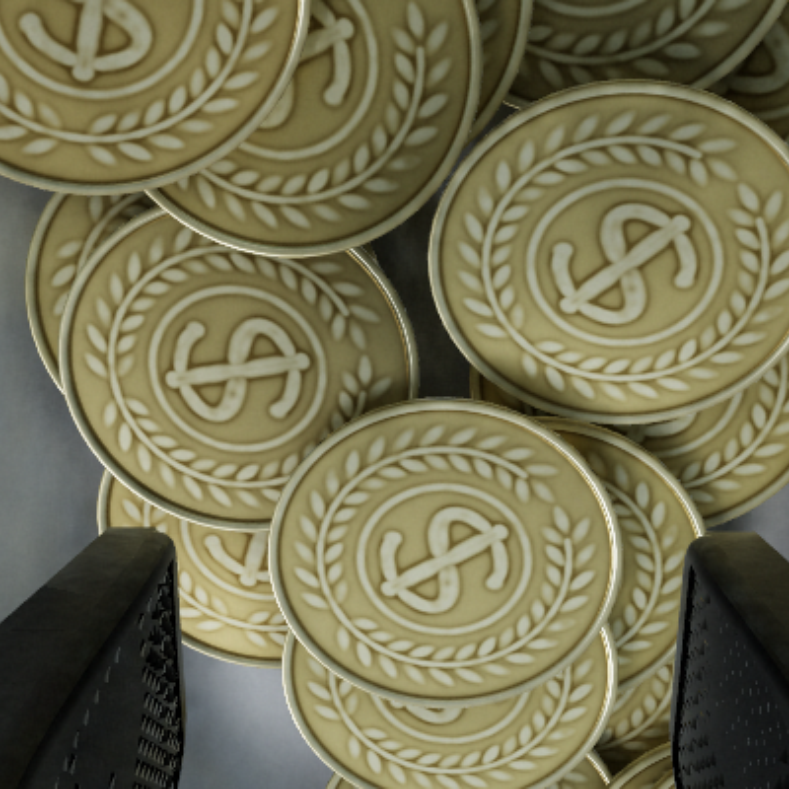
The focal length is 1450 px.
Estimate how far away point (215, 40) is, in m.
0.117
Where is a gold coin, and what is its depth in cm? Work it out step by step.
Location: (505, 541)
Opposite edges: (268, 552), (623, 552)
Size in the image = 623 - 268 = 355 px
True size ≈ 3.4 cm
Distance from the camera = focal length × true size / size in the image = 1450 × 3.4 / 355 = 13.9 cm
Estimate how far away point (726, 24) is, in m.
0.116
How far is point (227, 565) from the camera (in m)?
0.150
